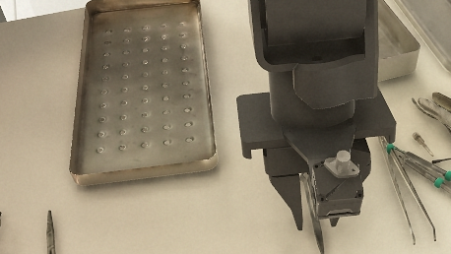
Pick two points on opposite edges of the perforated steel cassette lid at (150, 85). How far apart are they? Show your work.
Actual size ≈ 12.8 cm
Endpoints: (76, 93), (208, 79)
Size in pixels = √((208 - 76)² + (93 - 79)²) = 133 px
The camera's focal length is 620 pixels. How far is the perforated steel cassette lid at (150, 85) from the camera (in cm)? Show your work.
Distance from the camera = focal length × actual size / size in pixels = 620 × 12.8 / 133 = 59.7 cm
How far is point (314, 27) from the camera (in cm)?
36.1
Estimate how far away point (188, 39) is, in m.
0.66
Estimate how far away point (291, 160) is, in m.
0.41
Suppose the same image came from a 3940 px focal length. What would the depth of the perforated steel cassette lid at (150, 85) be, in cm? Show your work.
Distance from the camera = focal length × actual size / size in pixels = 3940 × 12.8 / 133 = 379.2 cm
